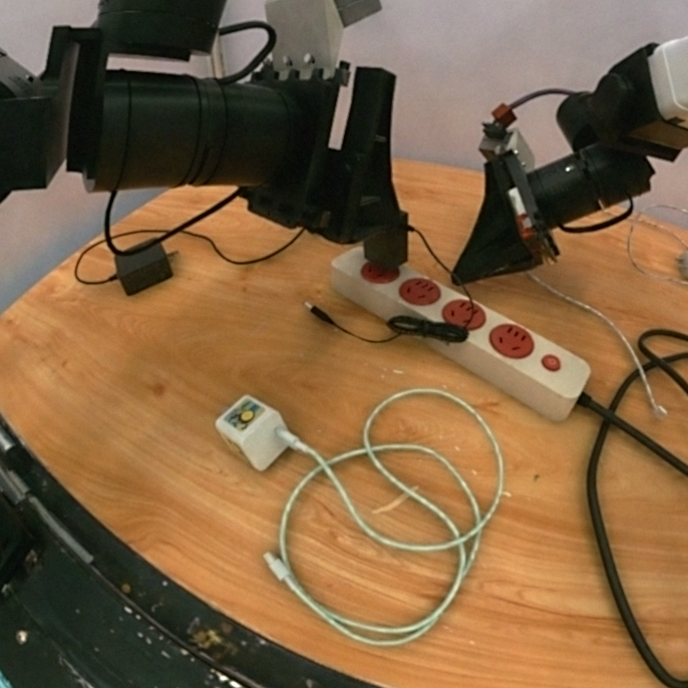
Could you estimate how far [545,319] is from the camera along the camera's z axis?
33.6cm

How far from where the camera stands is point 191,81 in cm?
13.4

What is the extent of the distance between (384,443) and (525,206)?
0.21m

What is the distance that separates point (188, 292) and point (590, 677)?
0.47 m

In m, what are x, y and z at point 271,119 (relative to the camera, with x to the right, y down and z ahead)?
(-0.036, -0.107, 0.163)

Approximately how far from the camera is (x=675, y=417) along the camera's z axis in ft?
0.79

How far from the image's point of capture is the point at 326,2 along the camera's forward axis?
135 millimetres

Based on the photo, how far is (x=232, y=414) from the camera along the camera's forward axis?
23.9 centimetres

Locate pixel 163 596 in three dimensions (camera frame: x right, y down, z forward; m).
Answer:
(-0.115, 0.162, 0.193)

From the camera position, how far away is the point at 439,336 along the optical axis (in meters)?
0.29

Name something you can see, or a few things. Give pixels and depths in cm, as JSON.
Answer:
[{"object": "power strip cable", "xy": [590, 476], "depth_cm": 20.6}, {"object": "small adapter cable", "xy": [430, 332], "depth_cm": 29.5}, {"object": "white power strip", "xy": [528, 367], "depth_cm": 25.9}, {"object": "white plug", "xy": [247, 417], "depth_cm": 23.4}]

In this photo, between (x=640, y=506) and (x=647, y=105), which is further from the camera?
(x=640, y=506)

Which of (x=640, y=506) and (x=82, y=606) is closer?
(x=82, y=606)

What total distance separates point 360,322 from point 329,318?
2.8 centimetres

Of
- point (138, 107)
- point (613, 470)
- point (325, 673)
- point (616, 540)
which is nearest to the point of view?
point (138, 107)

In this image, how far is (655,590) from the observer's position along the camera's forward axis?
0.507ft

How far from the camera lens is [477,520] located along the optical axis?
0.683ft

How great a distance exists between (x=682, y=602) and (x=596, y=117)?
35.3 cm
